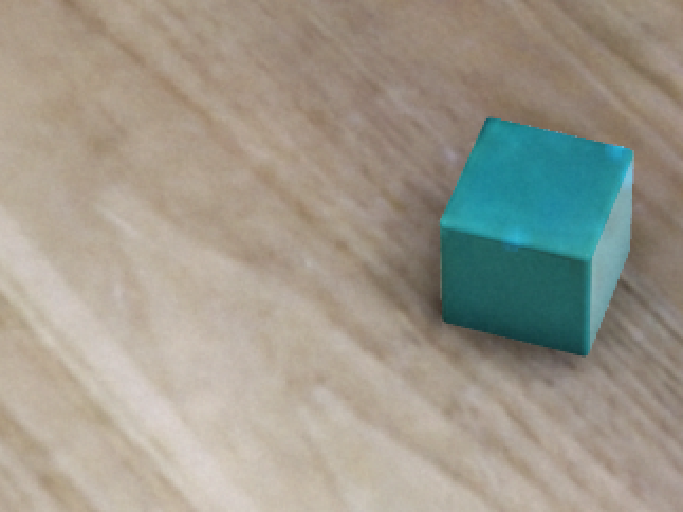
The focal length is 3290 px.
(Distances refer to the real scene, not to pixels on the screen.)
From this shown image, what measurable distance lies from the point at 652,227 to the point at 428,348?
47 millimetres

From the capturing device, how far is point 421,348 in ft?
1.814

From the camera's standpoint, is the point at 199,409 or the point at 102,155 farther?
the point at 102,155

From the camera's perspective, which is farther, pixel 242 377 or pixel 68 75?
pixel 68 75

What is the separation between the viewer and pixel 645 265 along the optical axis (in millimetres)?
563

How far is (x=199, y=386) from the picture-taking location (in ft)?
1.803

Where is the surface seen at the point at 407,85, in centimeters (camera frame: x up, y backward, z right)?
(3.1, -59.4, 1.2)

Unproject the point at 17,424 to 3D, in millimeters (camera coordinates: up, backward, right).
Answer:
(-28, -546, -54)

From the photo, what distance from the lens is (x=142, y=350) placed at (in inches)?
21.86

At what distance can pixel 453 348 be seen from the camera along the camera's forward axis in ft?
1.813

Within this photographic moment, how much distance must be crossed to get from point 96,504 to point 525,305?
0.078 metres

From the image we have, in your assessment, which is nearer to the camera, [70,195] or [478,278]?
[478,278]

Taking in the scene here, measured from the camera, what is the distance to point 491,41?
1.971 feet

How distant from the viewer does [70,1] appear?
61.2 centimetres

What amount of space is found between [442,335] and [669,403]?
0.040 meters

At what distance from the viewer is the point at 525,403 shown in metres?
0.544

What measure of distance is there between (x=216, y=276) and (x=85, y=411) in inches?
1.42
